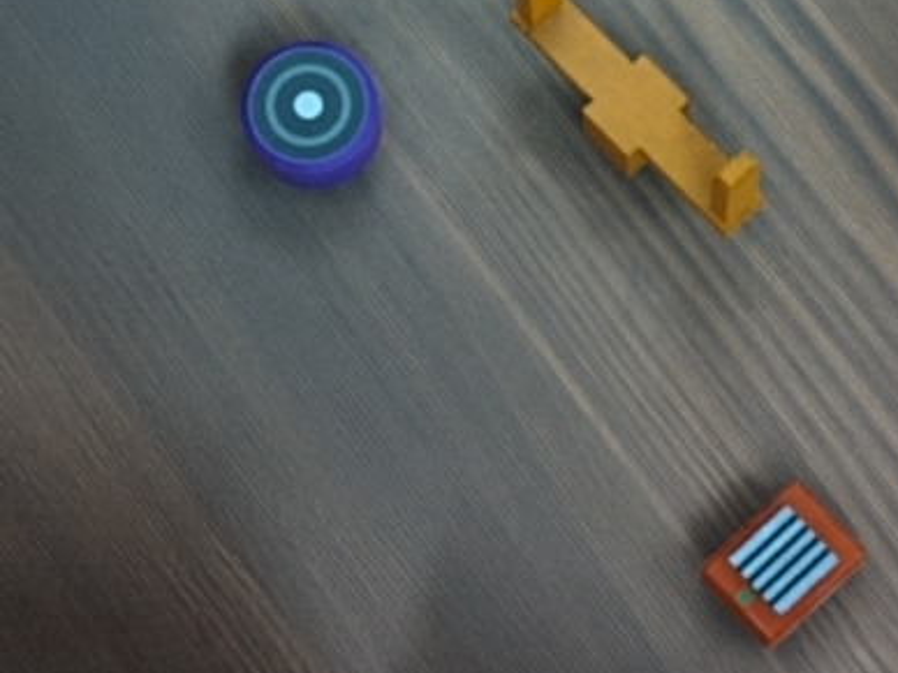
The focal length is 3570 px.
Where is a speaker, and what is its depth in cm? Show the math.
Position in the image: (295, 95)
Edge pixels: (311, 41), (311, 189)
Apparent size = 189 - 41 = 148 px
True size ≈ 5.0 cm
Depth = focal length * true size / apparent size = 3570 * 5.0 / 148 = 120.6 cm
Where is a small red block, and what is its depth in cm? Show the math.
Position in the image: (792, 530)
Edge pixels: (731, 612), (833, 518)
Apparent size = sqrt((833 - 731)^2 + (612 - 518)^2) = 139 px
True size ≈ 4.5 cm
Depth = focal length * true size / apparent size = 3570 * 4.5 / 139 = 115.6 cm
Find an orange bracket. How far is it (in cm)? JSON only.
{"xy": [637, 130], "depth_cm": 117.7}
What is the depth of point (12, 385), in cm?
119.1
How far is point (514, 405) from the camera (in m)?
1.187
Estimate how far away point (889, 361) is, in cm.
118.9
